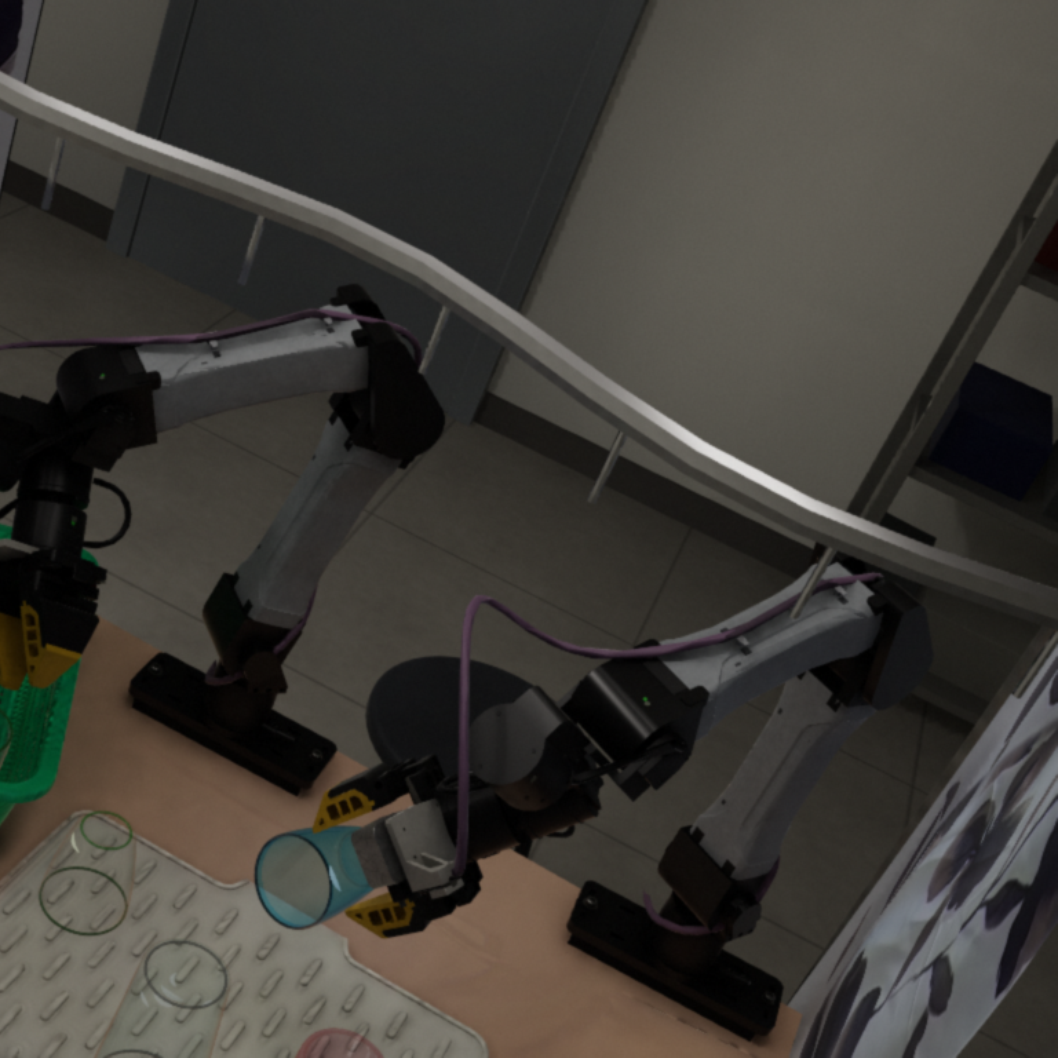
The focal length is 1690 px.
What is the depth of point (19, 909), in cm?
135.4
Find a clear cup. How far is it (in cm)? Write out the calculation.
Position in the image: (106, 872)
Edge pixels: (75, 933), (106, 810)
Span in the image = √((106 - 75)² + (933 - 810)²) = 127 px
Actual span ≈ 10.1 cm
Distance from the camera = focal length · actual span / span in the image = 1690 · 10.1 / 127 = 134.4 cm
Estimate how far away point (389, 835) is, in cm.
113.7
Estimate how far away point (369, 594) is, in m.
3.24
